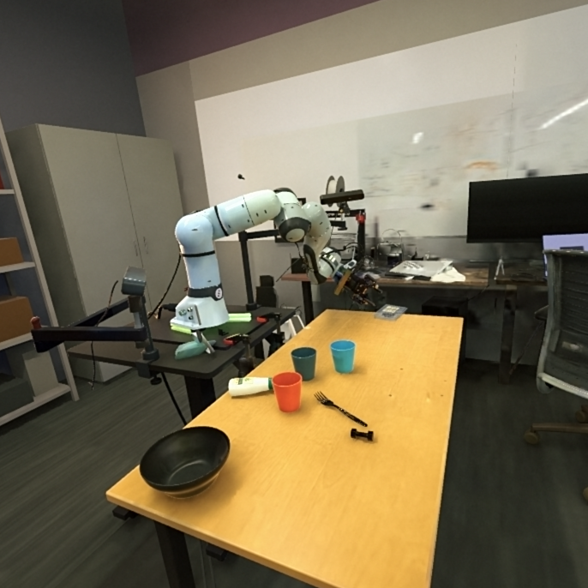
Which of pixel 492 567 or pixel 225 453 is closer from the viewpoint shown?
pixel 225 453

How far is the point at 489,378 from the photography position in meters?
2.41

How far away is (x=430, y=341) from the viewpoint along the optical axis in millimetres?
1280

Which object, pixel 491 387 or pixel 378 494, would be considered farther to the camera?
pixel 491 387

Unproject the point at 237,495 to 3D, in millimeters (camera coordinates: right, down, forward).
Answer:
(-106, 379, 680)

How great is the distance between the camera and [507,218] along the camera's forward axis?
87.29 inches

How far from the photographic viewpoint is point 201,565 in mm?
1324

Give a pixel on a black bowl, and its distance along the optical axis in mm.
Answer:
(187, 453), 776 mm

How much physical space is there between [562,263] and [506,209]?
1.01 meters

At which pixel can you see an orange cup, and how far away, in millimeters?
[291, 382], 968 millimeters

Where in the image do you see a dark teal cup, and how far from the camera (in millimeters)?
(301, 364), 1054 millimeters

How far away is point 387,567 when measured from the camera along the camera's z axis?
0.52m

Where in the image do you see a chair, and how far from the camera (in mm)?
(582, 360), 1382 mm

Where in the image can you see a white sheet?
(411, 266)

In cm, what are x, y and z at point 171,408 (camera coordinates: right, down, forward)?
(-80.9, 75.6, 240.0)

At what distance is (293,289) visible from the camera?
3.27 metres

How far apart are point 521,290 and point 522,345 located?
40.6 centimetres

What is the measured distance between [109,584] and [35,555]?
0.38 metres

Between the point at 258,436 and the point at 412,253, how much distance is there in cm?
219.5

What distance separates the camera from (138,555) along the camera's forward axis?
138.6cm

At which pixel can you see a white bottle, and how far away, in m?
(257, 383), 1.021 m

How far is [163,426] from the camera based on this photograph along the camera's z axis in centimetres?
220.8
